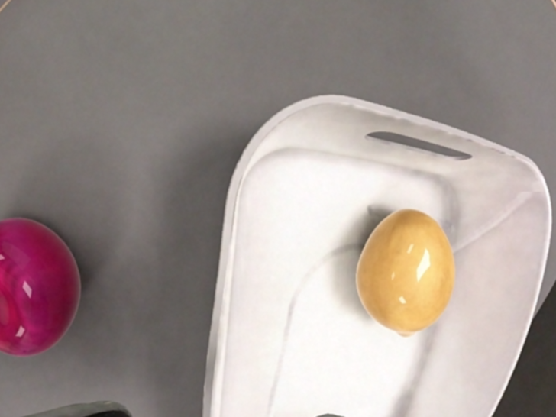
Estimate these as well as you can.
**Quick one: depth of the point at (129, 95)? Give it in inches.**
6.9

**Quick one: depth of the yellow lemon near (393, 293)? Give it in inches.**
6.8

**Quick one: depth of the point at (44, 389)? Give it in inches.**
6.9

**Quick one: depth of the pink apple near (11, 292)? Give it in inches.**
4.3

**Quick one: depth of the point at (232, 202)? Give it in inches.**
4.2

